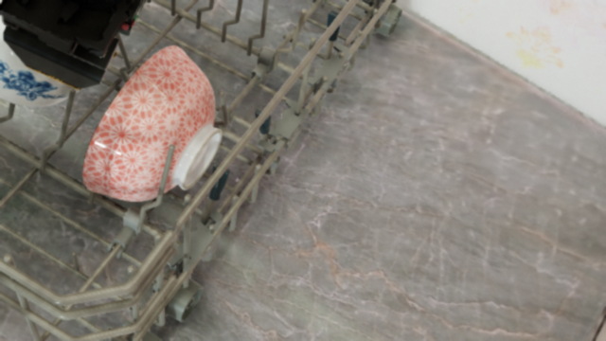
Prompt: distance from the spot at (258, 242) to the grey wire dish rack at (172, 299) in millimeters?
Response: 93

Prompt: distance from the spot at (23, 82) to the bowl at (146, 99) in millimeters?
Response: 85

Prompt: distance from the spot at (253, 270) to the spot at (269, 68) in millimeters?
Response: 169

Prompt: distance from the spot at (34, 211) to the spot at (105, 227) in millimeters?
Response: 55

